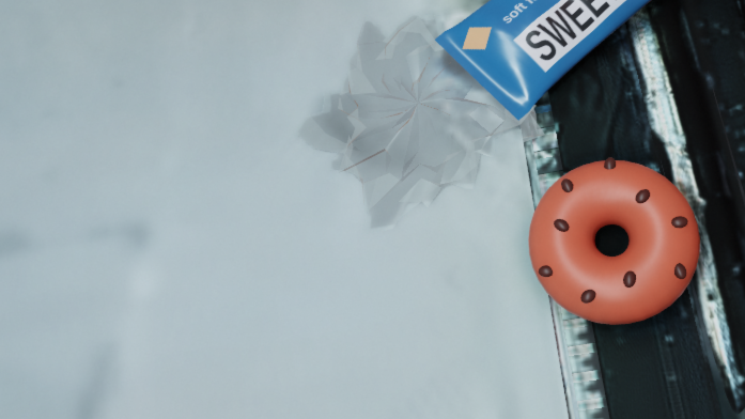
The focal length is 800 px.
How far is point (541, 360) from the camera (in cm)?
33.1
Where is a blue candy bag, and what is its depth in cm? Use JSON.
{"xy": [552, 39], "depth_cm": 36.4}
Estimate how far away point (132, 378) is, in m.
0.36
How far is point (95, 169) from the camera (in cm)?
39.7
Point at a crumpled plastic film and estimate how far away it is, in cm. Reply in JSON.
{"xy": [425, 130], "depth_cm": 36.7}
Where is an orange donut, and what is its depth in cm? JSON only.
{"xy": [562, 226], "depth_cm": 32.8}
